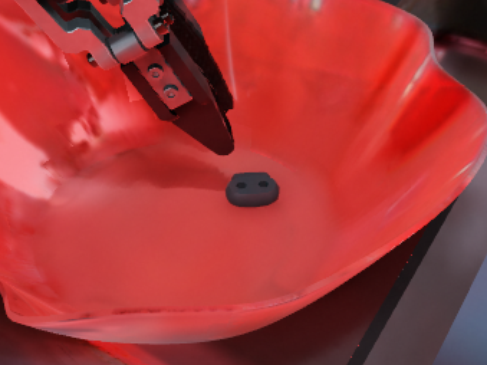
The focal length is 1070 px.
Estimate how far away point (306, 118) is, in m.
0.466
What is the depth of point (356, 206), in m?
0.434
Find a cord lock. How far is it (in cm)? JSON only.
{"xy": [256, 196], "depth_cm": 43.9}
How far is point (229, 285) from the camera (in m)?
0.408
